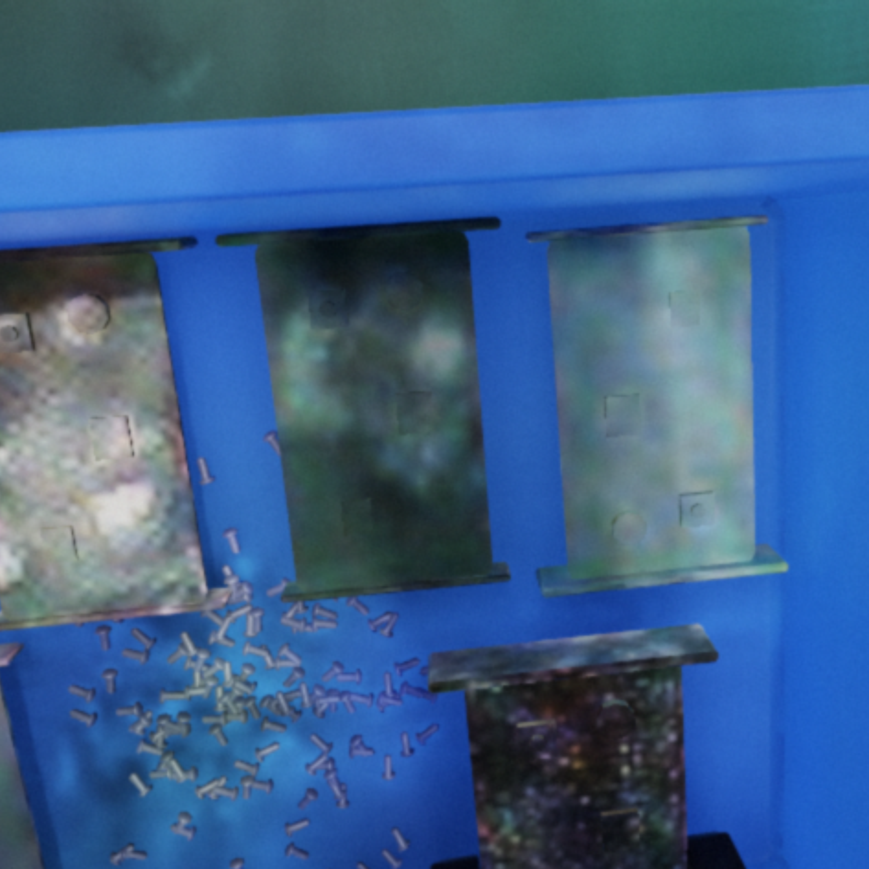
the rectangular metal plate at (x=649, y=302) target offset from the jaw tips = Right by 13 mm, then up by 97 mm, then forward by 21 mm
